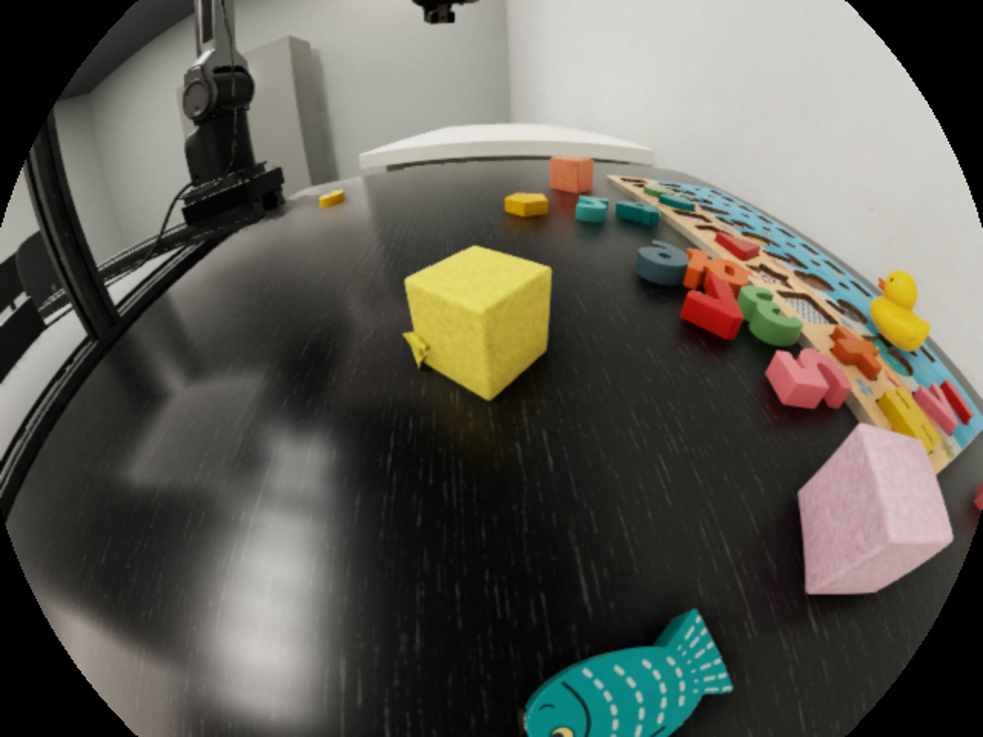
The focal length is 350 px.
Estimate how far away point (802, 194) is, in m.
0.286
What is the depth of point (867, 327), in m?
0.130
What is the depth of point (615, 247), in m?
0.208
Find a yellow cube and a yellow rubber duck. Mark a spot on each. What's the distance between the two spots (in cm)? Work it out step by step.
Yellow cube: pixel (484, 315), depth: about 9.1 cm
Yellow rubber duck: pixel (882, 313), depth: about 11.8 cm
Difference in the image plane: about 24.5 cm
Depth difference = 11.8 - 9.1 = 2.7 cm
Distance = sqrt(difference in the image plane^2 + depth difference^2) = sqrt(24.5^2 + 2.7^2) = 24.6 cm
